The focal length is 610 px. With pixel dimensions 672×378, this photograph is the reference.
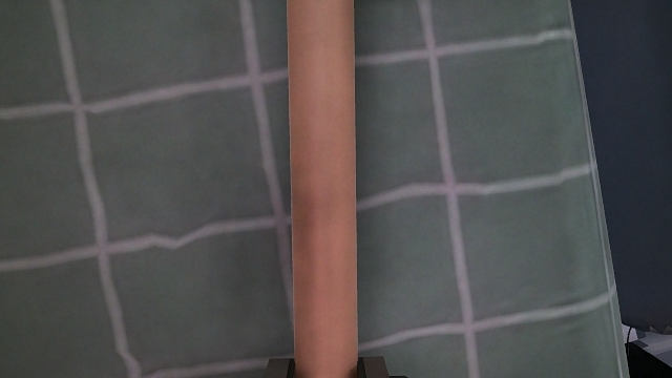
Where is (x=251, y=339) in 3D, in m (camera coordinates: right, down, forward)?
(-0.024, 0.042, 0.170)

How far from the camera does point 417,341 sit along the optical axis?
0.174 m

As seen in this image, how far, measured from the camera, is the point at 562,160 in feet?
0.562

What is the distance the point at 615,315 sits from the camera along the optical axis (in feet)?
0.611

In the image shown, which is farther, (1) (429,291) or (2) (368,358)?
(1) (429,291)

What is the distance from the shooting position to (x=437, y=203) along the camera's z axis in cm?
17.0

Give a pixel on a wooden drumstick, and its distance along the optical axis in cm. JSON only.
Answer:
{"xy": [313, 257], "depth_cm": 13.6}

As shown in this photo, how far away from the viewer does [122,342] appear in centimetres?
16.8

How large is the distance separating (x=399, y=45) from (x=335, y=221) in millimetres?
58

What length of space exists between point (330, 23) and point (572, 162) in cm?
8.5

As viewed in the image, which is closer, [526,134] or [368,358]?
[368,358]

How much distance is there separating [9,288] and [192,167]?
59 millimetres

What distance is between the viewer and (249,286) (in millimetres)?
169

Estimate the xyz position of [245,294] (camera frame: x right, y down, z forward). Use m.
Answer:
(-0.025, 0.029, 0.169)

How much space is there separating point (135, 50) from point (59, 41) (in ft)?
0.064

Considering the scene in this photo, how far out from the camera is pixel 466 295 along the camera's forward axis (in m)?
0.174

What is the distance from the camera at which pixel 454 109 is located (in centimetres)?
16.8
